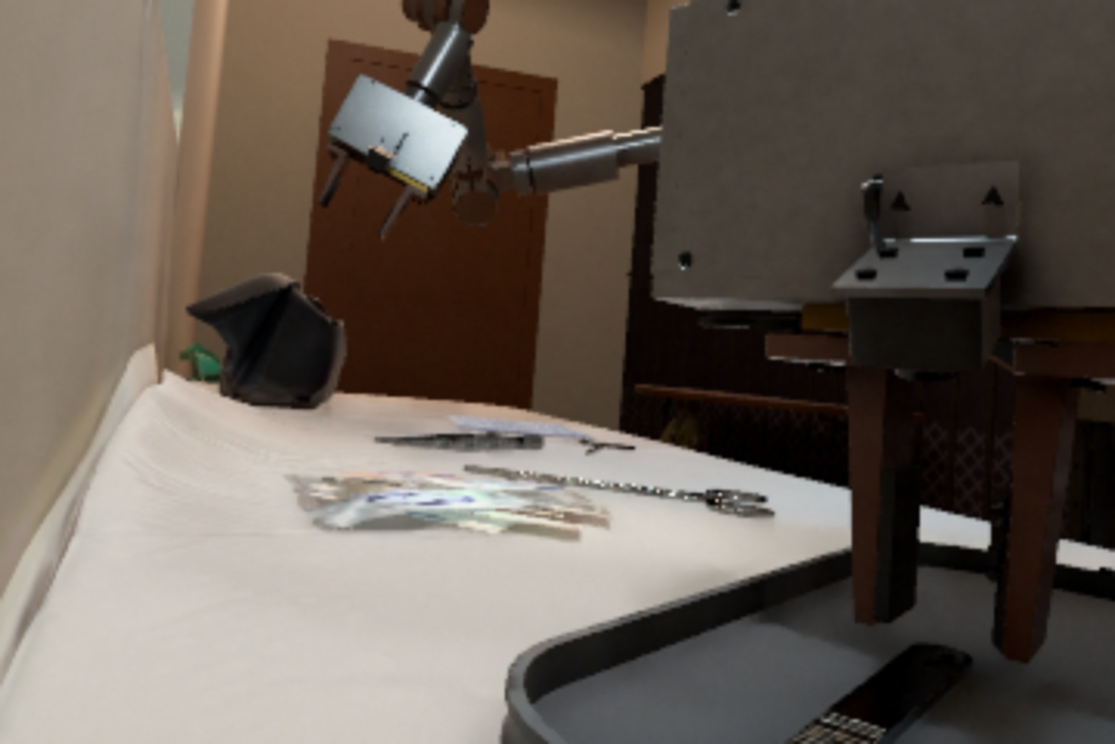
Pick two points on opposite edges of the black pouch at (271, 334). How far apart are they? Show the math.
Physical size ≈ 13.3 cm
Edges: (249, 279), (301, 408)
Apparent size = √((301 − 249)² + (408 − 279)²) = 139 px
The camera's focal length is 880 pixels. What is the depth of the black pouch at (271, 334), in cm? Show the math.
Distance from the camera = focal length × physical size / apparent size = 880 × 13.3 / 139 = 84.2 cm
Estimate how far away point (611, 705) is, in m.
0.160
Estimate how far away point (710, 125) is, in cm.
23.4
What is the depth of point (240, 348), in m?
0.815
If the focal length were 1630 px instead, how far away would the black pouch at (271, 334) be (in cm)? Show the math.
Distance from the camera = focal length × physical size / apparent size = 1630 × 13.3 / 139 = 156.0 cm
